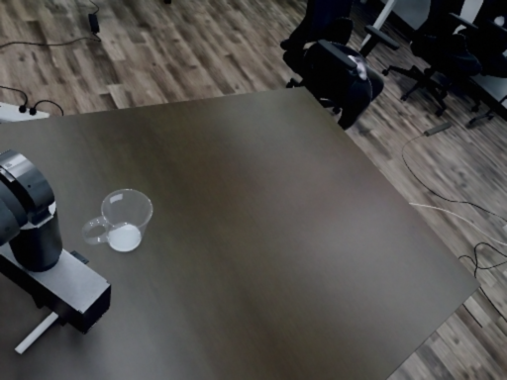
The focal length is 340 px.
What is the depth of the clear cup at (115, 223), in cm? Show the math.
Real size ≈ 11.0 cm
Opposite edges: (107, 243), (130, 189)
Size in the image = √((130 - 107)² + (243 - 189)²) = 59 px
Distance from the camera = focal length × real size / size in the image = 340 × 11.0 / 59 = 63.4 cm
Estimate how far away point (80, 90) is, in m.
1.93
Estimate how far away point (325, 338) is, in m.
0.68
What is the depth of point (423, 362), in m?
1.61
